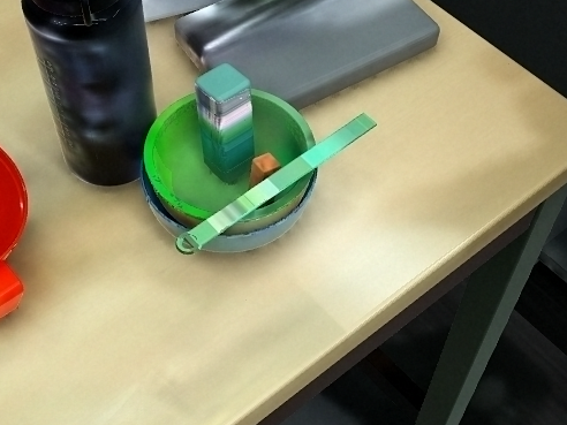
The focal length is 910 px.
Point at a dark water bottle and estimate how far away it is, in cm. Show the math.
Pixel: (105, 63)
Endpoints: (45, 89), (152, 73)
Size in the image = √((152 - 45)² + (89 - 73)²) = 108 px
True size ≈ 8.7 cm
Distance from the camera = focal length · true size / size in the image = 910 · 8.7 / 108 = 73.3 cm
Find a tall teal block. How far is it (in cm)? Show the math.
Pixel: (220, 83)
Endpoints: (220, 64), (232, 180)
Size in the image = √((232 - 220)² + (180 - 64)²) = 117 px
True size ≈ 10.3 cm
Distance from the camera = focal length · true size / size in the image = 910 · 10.3 / 117 = 80.1 cm
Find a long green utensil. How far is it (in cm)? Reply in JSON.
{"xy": [284, 173], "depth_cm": 73.2}
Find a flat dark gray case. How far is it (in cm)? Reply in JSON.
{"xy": [316, 6], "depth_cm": 89.5}
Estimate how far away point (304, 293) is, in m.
0.75
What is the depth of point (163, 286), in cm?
75.6
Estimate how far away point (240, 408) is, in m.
0.70
